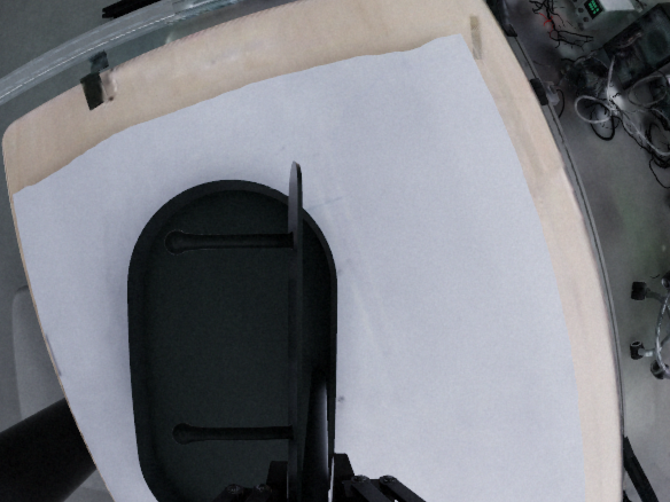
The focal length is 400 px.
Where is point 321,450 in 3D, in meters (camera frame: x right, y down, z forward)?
(-0.004, 0.091, 0.165)

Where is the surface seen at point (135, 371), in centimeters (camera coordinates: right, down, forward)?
(-15.4, 9.5, 27.3)

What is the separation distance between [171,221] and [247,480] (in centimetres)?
23.0

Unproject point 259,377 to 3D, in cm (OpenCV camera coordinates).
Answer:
(-5.9, 10.1, 30.2)

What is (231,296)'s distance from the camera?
303mm

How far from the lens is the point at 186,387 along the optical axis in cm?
29.5

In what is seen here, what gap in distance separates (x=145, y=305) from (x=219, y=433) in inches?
8.32

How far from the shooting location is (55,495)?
1.113 ft

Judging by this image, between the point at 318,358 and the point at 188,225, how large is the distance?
149mm

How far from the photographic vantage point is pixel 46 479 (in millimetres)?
332

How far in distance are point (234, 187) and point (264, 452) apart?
0.219 meters

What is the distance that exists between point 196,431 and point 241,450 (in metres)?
0.211

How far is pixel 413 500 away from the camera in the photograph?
11.0 centimetres

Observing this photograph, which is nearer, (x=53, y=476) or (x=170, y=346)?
(x=170, y=346)

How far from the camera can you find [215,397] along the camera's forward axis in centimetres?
29.7

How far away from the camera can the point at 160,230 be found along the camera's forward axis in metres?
0.299

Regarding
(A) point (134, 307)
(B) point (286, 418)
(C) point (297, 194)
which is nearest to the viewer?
(C) point (297, 194)

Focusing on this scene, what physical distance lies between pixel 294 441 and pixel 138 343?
21.4cm

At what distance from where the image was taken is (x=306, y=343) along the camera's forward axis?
0.307m

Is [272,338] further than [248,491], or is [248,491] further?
[272,338]

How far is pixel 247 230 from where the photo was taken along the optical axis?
1.006 feet

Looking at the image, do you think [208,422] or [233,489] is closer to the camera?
[233,489]

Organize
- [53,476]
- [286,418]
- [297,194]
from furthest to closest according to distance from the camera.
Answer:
[53,476] > [286,418] > [297,194]
